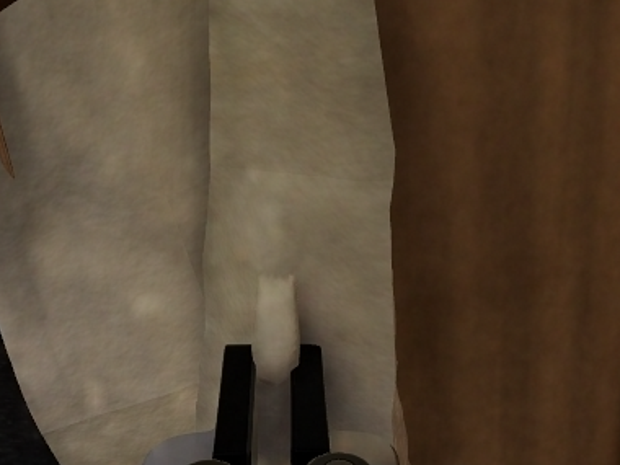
The range from the camera to point [549, 333] is 20.0 cm.
Of point [418, 395] and point [353, 214], the more remote from the camera is point [418, 395].
Between point [526, 345] and point [274, 211], the lens is nearest to point [274, 211].
Comparing point [18, 395] and point [131, 79], the more distant object is point [18, 395].
